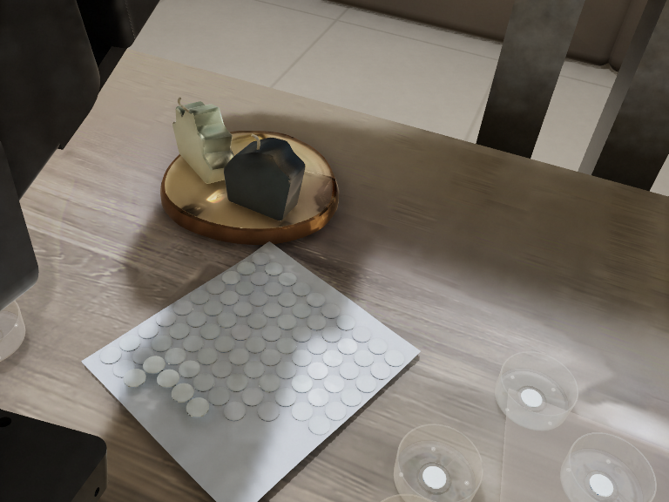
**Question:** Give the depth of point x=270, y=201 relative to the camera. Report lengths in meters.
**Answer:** 0.382 m

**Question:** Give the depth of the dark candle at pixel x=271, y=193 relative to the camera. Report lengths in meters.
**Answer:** 0.378 m

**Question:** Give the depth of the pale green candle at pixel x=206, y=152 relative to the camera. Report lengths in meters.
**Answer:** 0.393 m

